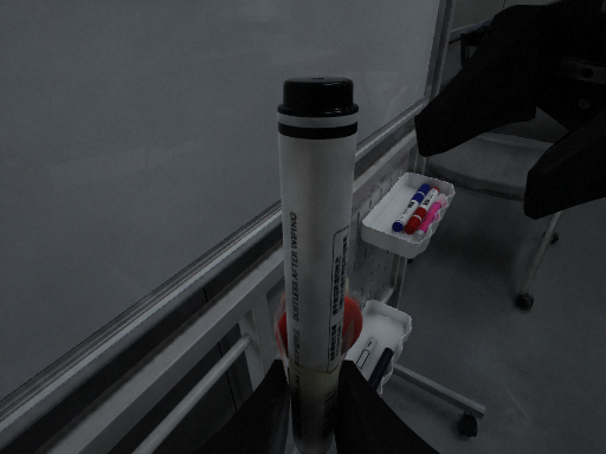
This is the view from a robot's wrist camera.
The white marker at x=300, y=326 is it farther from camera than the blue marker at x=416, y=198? No.
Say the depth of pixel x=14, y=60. Somewhere near 10.7 centimetres.
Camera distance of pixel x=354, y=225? Around 44.5 centimetres.
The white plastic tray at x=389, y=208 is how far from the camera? Maybe 53.6 centimetres.
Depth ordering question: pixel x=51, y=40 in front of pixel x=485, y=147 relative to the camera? Yes.
